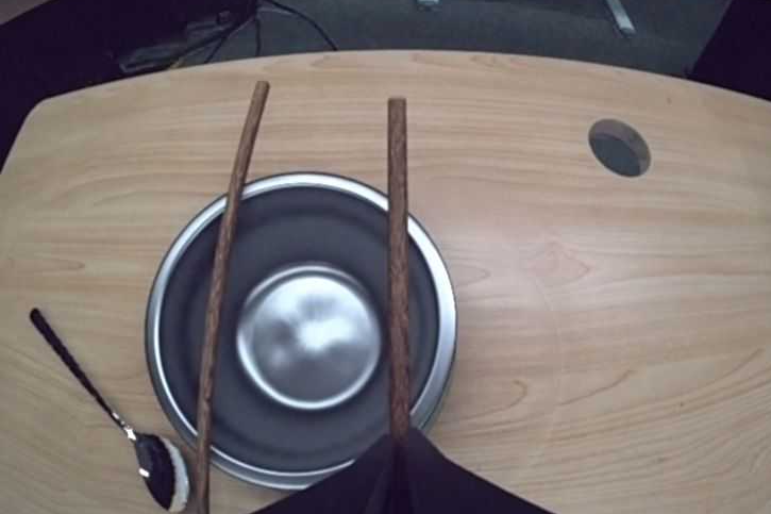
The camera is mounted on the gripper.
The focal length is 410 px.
### How far sideways must you move the gripper to be aligned with the metal spoon?
left: 5.1 inches

### How far sideways must you move the gripper to be aligned with the brown wooden chopstick at (212, 307)?
left: 3.1 inches

### Tool tip moves 0.9 inches along its heading. Still short of the metal spoon afterwards?
yes

### Question for the scene: gripper goes 1 inch ahead in its facing direction — is the brown wooden chopstick at (212, 307) still beyond it?
yes

### Gripper-frame vertical error to the metal spoon?
down: 3.0 inches

